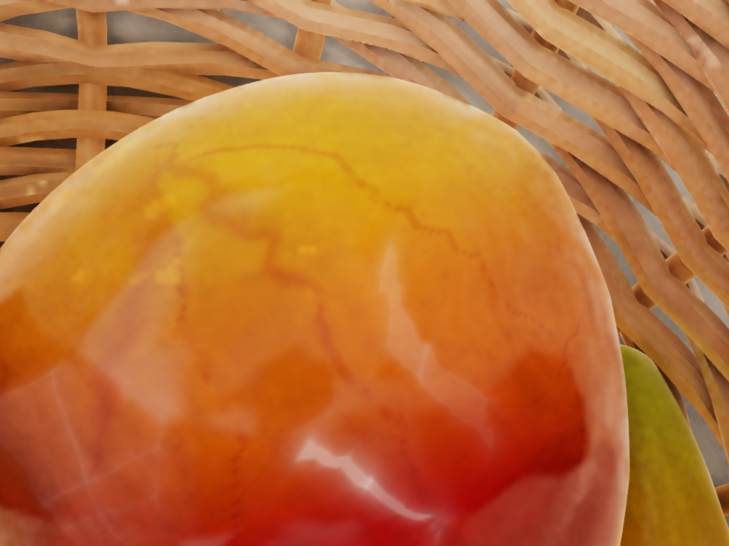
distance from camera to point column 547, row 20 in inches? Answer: Roughly 4.2 inches from the viewpoint.
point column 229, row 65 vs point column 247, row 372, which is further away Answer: Point column 229, row 65 is deeper.
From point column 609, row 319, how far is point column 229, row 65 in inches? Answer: About 2.9 inches, straight-line.
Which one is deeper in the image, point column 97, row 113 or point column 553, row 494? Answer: That would be point column 97, row 113.
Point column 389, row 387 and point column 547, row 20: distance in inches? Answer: Somewhere around 2.3 inches.
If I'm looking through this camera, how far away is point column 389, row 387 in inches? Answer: Around 2.5 inches.
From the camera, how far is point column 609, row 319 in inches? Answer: 3.1 inches from the camera.
